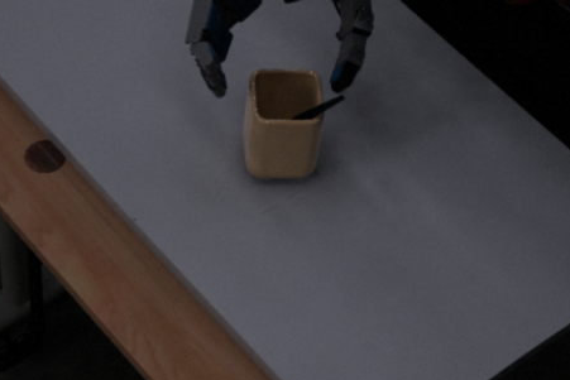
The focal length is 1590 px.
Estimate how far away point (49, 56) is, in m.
1.97
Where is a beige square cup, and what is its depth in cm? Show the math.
Position in the image: (277, 140)
Opposite edges: (283, 69), (283, 178)
Apparent span = 178 - 69 = 109 px
Actual span ≈ 12.7 cm
Distance from the camera = focal length · actual span / apparent span = 1590 · 12.7 / 109 = 185.3 cm
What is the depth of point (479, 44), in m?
2.43
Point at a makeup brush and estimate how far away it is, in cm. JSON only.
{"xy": [320, 107], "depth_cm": 177.4}
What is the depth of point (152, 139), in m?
1.90
